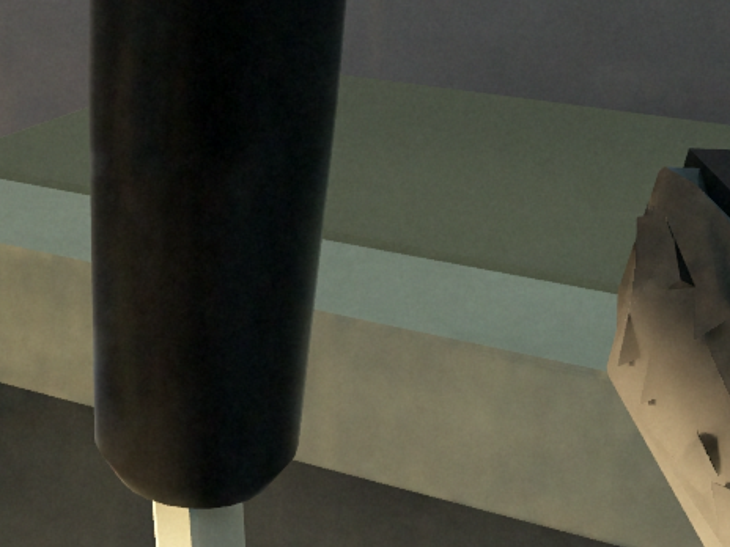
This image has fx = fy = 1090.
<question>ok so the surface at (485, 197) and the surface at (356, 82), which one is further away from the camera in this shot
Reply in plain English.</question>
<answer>Between the surface at (485, 197) and the surface at (356, 82), the greater distance from the camera belongs to the surface at (356, 82).</answer>
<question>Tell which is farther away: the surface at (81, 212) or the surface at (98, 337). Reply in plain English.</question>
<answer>Between the surface at (81, 212) and the surface at (98, 337), the more distant from the lens is the surface at (81, 212).</answer>
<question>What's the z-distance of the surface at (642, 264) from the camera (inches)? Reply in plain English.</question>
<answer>The photo places the surface at (642, 264) at a depth of 2.7 inches.</answer>
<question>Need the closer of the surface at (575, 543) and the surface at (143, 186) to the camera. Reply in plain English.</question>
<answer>Between the surface at (575, 543) and the surface at (143, 186), the one more in the foreground is the surface at (143, 186).</answer>
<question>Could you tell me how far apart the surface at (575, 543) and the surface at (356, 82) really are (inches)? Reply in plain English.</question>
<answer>Between the surface at (575, 543) and the surface at (356, 82), the distance is 10.5 inches.</answer>
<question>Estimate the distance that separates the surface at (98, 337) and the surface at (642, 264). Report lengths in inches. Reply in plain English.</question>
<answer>As the crow flies, the surface at (98, 337) to the surface at (642, 264) is 2.4 inches.</answer>
